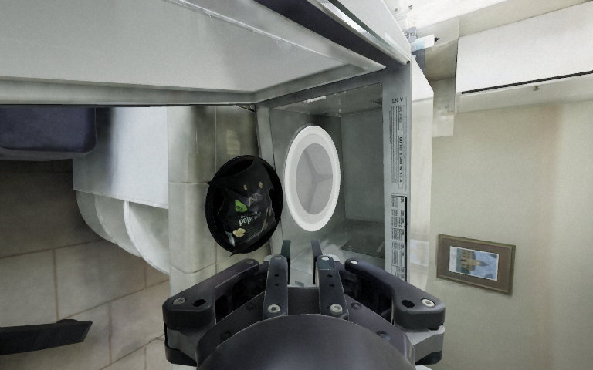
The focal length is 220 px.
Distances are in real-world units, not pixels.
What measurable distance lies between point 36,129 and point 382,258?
0.774 meters

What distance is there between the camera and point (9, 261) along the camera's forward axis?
77.7 centimetres

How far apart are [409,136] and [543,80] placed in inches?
68.96

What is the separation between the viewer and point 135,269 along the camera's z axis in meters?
1.095

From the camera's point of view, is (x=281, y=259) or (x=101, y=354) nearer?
(x=281, y=259)

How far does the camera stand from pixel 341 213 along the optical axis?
735mm

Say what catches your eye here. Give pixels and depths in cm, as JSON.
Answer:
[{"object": "soap bottle", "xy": [421, 42], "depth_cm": 141.2}, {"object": "black snack bag", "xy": [242, 193], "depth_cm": 35.5}]

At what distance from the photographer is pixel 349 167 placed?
716mm

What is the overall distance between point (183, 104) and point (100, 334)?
1.284 meters

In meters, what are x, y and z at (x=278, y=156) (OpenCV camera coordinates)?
(-0.039, -0.060, 0.460)

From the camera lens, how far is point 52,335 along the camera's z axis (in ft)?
2.595

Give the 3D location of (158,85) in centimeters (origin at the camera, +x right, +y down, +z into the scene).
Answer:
(-15.7, -11.3, 24.6)

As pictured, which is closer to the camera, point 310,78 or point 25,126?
point 310,78

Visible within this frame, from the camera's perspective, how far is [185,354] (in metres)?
0.097

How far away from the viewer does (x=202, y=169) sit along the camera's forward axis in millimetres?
374

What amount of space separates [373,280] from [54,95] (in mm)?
303

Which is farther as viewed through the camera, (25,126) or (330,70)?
(25,126)

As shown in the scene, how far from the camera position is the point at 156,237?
61.3 centimetres
